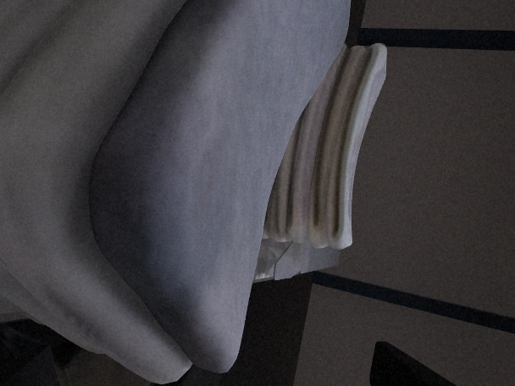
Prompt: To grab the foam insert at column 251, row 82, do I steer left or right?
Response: Should be right.

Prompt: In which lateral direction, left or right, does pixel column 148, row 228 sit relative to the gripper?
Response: That's left.

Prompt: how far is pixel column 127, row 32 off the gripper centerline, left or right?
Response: Around 4.5 centimetres left.

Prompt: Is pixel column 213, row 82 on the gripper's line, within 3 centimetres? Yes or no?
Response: no

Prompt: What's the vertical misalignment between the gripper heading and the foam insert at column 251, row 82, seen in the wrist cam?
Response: Looks like 5.8 centimetres up.

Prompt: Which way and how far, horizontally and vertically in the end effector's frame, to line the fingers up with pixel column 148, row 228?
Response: Go 2.6 centimetres left and 1.7 centimetres up.

